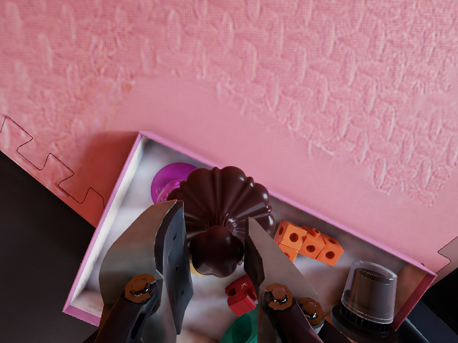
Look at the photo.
Question: Compute the distance between the fingertips and the orange linked cubes at (315, 243). Measure in m.
Answer: ~0.141 metres

